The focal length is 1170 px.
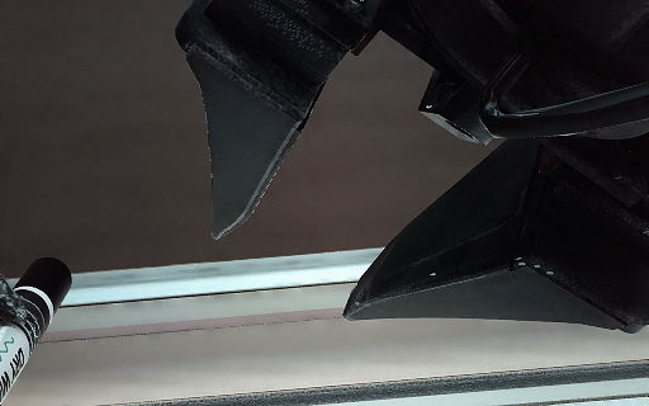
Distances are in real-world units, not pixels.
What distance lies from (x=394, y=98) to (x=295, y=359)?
136 mm

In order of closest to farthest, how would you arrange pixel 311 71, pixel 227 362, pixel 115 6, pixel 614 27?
pixel 614 27, pixel 311 71, pixel 227 362, pixel 115 6

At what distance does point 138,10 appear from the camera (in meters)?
0.541

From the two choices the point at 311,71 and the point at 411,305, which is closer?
the point at 311,71

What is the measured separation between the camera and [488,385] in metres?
0.462

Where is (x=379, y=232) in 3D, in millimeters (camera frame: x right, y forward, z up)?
(27, 571, -15)

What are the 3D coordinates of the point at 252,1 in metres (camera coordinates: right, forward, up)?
(-0.012, 0.202, 0.035)

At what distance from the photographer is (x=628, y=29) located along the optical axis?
0.579ft

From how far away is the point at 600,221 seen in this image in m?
0.227

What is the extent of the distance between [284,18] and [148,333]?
1.185ft

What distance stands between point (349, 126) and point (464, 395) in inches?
6.27

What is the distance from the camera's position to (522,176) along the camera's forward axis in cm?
23.8

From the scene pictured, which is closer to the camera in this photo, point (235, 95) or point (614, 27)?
point (614, 27)

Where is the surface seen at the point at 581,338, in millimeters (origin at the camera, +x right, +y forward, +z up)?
(108, 493, -57)

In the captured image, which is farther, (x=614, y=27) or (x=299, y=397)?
(x=299, y=397)

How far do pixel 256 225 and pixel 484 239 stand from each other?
13.42 inches

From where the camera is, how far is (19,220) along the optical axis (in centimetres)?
56.8

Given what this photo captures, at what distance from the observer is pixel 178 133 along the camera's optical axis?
55.7 cm

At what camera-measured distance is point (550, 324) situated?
0.511 m

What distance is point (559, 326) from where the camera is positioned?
1.665 ft

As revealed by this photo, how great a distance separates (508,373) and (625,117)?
32.0 centimetres

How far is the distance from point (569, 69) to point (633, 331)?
62 millimetres

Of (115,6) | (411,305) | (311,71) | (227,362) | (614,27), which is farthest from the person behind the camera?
(115,6)
